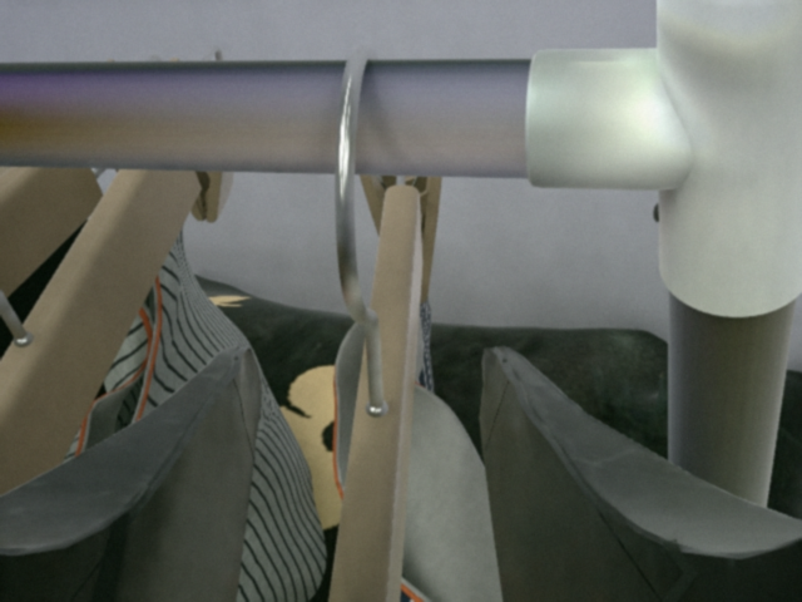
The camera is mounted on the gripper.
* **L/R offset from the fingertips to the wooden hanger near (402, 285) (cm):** right by 0.6
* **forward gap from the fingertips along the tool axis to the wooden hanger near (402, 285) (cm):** 5.7
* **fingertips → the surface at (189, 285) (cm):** 24.9
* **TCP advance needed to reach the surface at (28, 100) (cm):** 3.9
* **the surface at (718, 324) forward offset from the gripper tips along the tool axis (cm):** 0.8
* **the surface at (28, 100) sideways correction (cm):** left by 5.9
